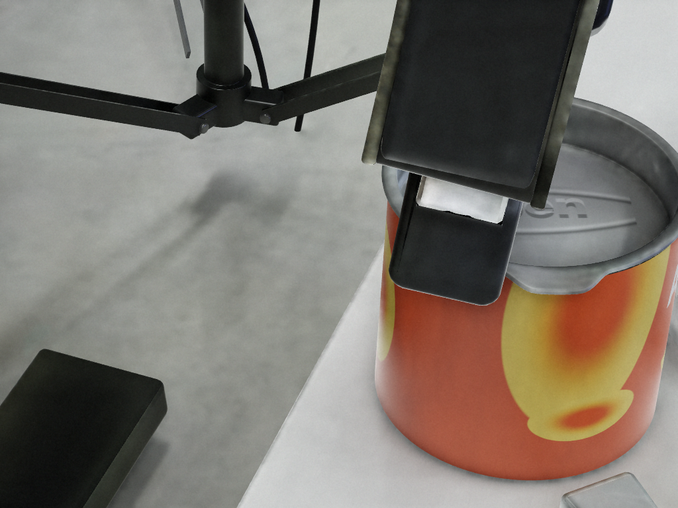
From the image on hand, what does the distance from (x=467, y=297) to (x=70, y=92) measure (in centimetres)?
77.6

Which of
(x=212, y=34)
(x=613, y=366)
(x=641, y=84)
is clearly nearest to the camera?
(x=613, y=366)

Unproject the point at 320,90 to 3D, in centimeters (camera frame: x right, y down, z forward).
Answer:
(-1.0, -9.0, 127.1)

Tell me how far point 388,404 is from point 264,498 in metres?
0.04

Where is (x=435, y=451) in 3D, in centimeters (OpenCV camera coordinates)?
(2.1, 4.3, 50.0)

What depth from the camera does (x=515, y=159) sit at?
39.5 centimetres

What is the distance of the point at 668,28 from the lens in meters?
0.64

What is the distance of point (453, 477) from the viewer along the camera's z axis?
19.57 inches

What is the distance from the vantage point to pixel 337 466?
0.50m

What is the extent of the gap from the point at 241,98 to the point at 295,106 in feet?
0.10

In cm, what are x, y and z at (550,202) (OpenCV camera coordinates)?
(4.5, -1.1, 49.8)

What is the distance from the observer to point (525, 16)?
38.3 cm

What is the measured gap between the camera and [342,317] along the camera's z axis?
1.764 ft

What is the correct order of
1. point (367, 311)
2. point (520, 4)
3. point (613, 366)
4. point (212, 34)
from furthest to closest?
point (212, 34) > point (367, 311) > point (613, 366) > point (520, 4)

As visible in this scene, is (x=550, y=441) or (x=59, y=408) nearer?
(x=550, y=441)

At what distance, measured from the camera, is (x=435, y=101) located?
39.2 centimetres

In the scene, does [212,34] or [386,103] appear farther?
[212,34]

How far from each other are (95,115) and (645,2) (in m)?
0.58

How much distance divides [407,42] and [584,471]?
0.14 metres

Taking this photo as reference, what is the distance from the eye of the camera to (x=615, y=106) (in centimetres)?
61.1

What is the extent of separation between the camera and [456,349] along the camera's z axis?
0.48 metres

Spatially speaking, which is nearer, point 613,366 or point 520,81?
point 520,81

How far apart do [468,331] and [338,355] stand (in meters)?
0.06
